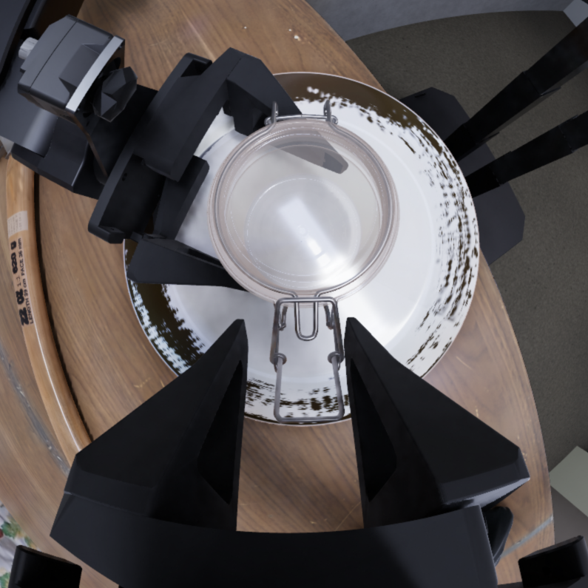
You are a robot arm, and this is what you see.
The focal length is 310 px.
(1) Am I right that the spot at (127, 203) is closer to the camera than the hammer at (29, 268), or not?
(1) No (2) Yes
Solution: 2
(2) Give me the range from the camera to the clear container at (328, 229).
(1) 0.109m (2) 0.168m
Solution: 1
(3) When you look at this picture and think about how far things are from the camera, which would you say is nearer, the spot at (458, 357) or the spot at (497, 239)?
(1) the spot at (458, 357) (2) the spot at (497, 239)
Solution: 1
(4) Straight-line distance, the hammer at (29, 268) to the clear container at (328, 229)?
(1) 0.162m (2) 0.100m (3) 0.263m (4) 0.062m
Solution: 3
(5) How far is the spot at (177, 166) to the spot at (497, 239)?
(1) 1.005m (2) 1.474m (3) 2.163m
Solution: 1
(6) Depth reading at the spot at (583, 115)?
(1) 0.225m (2) 0.136m
Solution: 1
